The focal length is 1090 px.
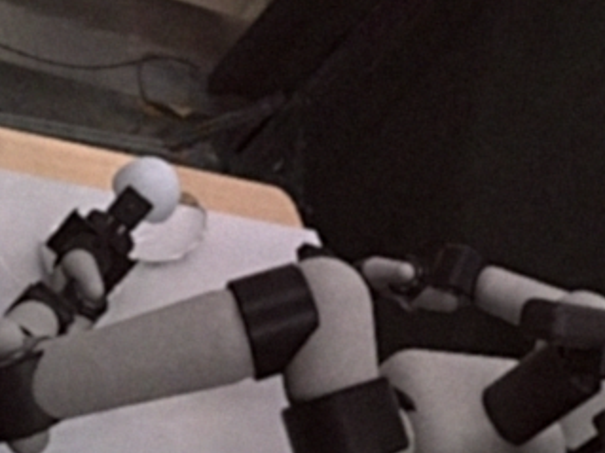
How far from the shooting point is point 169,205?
1.353 metres

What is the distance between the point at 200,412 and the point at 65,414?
564 mm

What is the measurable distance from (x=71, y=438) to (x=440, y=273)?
0.486 meters

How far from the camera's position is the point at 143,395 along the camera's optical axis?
34.92 inches

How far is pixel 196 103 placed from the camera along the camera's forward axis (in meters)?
3.085

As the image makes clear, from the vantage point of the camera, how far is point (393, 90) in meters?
2.932

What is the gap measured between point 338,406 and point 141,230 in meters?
0.778

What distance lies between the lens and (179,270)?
62.59 inches

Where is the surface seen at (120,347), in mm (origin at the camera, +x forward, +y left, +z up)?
(879, 145, -96)

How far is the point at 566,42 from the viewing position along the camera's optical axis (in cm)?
255.5

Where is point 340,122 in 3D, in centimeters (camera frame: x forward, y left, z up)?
(301.7, -10.5, 28.9)

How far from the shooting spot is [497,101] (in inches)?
105.74

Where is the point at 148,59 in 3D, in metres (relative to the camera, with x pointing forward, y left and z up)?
(3.059, 0.433, 0.470)

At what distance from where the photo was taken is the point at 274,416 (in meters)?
1.531

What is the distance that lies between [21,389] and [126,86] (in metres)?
2.119

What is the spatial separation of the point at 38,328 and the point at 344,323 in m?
0.342

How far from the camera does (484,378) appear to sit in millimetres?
1002
